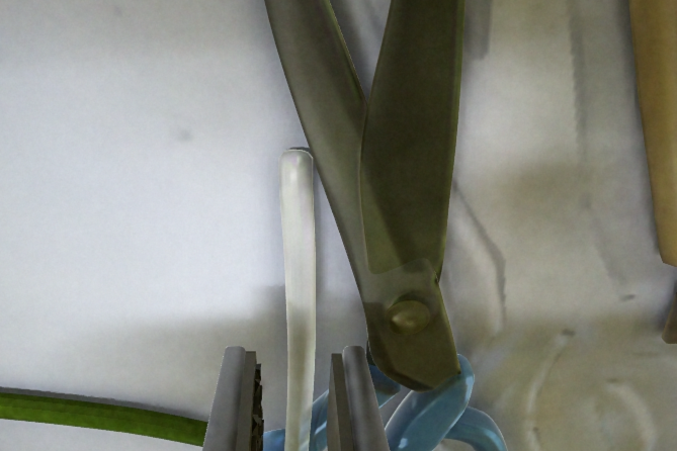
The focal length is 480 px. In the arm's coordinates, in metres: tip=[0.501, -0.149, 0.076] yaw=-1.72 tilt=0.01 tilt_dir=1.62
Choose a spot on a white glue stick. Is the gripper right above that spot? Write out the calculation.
White glue stick: at (295, 206)
Going straight down, the gripper lands at: (294, 333)
Error right in the image ≈ 0.000 m
Error up in the image ≈ 0.033 m
Image right, in the arm's axes = (cos(yaw), sin(yaw)) = (cos(-1.72), sin(-1.72)) = (-0.149, -0.989)
Image up, in the arm's axes = (-sin(yaw), cos(yaw)) = (0.989, -0.149)
Move = error right × image right + error up × image up = 0.000 × (-0.149, -0.989) + 0.033 × (0.989, -0.149) = (0.033, -0.005) m
Target = tip + move = (0.501, -0.149) + (0.033, -0.005) = (0.534, -0.154) m
Length of the move = √(0.033² + (-0.005)²) = 0.033 m
Lined up (within 0.02 m)? 0.033 ≥ 0.02, so no
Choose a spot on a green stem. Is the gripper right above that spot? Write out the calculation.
Green stem: at (175, 430)
Going straight down, the gripper lands at: (294, 333)
Error right in the image ≈ -0.034 m
Error up in the image ≈ -0.043 m
Image right, in the arm's axes = (cos(yaw), sin(yaw)) = (cos(-1.72), sin(-1.72)) = (-0.149, -0.989)
Image up, in the arm's axes = (-sin(yaw), cos(yaw)) = (0.989, -0.149)
Move = error right × image right + error up × image up = -0.034 × (-0.149, -0.989) + (-0.043) × (0.989, -0.149) = (-0.037, 0.040) m
Target = tip + move = (0.501, -0.149) + (-0.037, 0.040) = (0.464, -0.109) m
Length of the move = √((-0.037)² + 0.040²) = 0.054 m
Lined up (within 0.02 m)? 0.054 ≥ 0.02, so no
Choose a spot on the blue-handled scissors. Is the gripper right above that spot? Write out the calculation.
Blue-handled scissors: at (384, 154)
Going straight down, the gripper lands at: (294, 333)
Error right in the image ≈ 0.016 m
Error up in the image ≈ 0.046 m
Image right, in the arm's axes = (cos(yaw), sin(yaw)) = (cos(-1.72), sin(-1.72)) = (-0.149, -0.989)
Image up, in the arm's axes = (-sin(yaw), cos(yaw)) = (0.989, -0.149)
Move = error right × image right + error up × image up = 0.016 × (-0.149, -0.989) + 0.046 × (0.989, -0.149) = (0.043, -0.023) m
Target = tip + move = (0.501, -0.149) + (0.043, -0.023) = (0.544, -0.172) m
Length of the move = √(0.043² + (-0.023)²) = 0.049 m
Lined up (within 0.02 m)? 0.049 ≥ 0.02, so no
